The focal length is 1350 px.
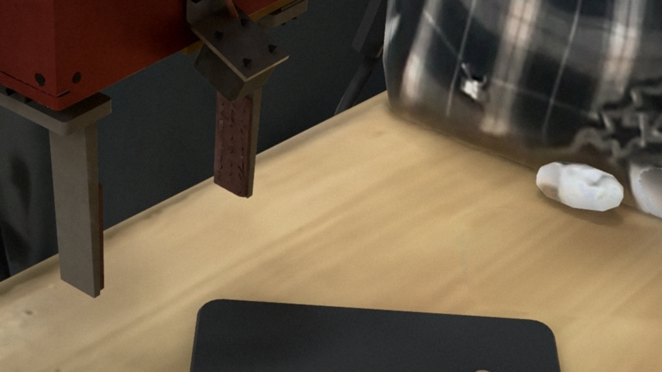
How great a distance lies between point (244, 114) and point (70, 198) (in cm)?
10.4

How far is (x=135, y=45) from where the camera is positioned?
51.1 cm

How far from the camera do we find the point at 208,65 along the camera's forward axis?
1.756 feet

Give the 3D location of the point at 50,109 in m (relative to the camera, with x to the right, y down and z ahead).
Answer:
(-0.105, -0.029, 0.506)

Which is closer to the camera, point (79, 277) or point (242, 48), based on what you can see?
point (242, 48)

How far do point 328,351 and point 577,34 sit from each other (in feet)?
0.84

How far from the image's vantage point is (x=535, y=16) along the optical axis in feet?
2.55

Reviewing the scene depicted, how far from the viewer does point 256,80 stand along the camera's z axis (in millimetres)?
537

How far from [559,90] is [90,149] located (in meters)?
0.34

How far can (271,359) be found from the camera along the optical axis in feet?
2.05

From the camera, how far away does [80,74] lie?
1.613 feet

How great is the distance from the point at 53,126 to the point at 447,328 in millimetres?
242

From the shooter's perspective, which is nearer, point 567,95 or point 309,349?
point 309,349

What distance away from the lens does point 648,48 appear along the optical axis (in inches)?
29.51

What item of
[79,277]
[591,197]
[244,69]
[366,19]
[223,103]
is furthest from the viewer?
[366,19]

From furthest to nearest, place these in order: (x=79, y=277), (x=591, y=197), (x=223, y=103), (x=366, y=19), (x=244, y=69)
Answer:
1. (x=366, y=19)
2. (x=591, y=197)
3. (x=223, y=103)
4. (x=79, y=277)
5. (x=244, y=69)

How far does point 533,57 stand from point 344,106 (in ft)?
0.90

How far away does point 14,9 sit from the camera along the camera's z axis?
479 mm

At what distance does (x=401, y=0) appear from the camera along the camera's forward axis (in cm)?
82.1

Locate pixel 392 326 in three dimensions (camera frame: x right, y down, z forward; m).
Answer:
(0.030, 0.068, 0.656)

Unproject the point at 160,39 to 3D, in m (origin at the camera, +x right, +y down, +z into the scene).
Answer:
(-0.066, -0.057, 0.523)

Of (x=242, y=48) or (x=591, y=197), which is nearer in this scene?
(x=242, y=48)

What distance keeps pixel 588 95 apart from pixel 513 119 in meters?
0.05
